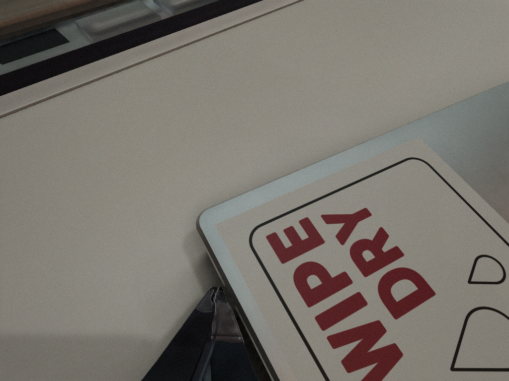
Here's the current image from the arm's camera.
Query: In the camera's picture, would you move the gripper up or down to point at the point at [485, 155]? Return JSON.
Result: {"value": "up"}
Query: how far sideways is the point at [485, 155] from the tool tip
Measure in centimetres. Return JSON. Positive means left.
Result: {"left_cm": -10.2}
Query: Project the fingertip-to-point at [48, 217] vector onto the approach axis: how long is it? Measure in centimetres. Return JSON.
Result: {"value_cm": 3.5}
